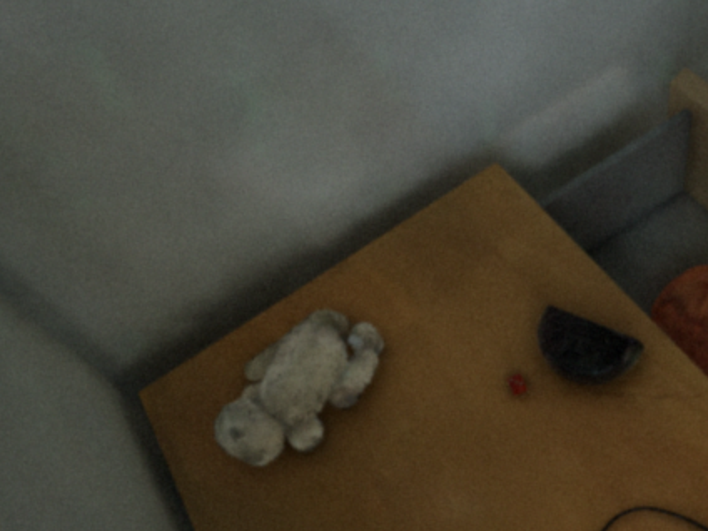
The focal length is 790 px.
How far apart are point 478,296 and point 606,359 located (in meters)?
0.166

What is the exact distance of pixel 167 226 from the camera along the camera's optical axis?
0.841m

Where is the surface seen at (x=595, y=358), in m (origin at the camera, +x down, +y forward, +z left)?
(0.087, 0.733, -0.226)

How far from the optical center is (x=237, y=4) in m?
0.703

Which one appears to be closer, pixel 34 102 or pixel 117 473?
pixel 34 102

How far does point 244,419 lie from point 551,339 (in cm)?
30.6

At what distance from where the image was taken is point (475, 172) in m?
1.024

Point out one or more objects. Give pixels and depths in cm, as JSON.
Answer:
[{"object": "white teddy bear", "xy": [319, 343], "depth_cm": 77.6}, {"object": "black half-moon-shaped gadget", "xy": [593, 354], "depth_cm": 73.5}]

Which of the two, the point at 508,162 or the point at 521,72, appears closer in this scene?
the point at 521,72

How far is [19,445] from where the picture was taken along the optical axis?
0.613 metres

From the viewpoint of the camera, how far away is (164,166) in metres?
0.785

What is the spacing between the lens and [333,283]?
91.4 cm

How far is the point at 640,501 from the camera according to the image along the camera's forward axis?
2.273ft

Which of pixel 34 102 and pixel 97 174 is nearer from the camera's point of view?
pixel 34 102

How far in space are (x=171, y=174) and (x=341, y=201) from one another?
223mm

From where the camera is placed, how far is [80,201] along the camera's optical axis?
0.767 metres

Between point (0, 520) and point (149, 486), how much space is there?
0.328 metres

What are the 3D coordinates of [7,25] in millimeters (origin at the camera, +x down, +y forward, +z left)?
(-187, 623, 270)
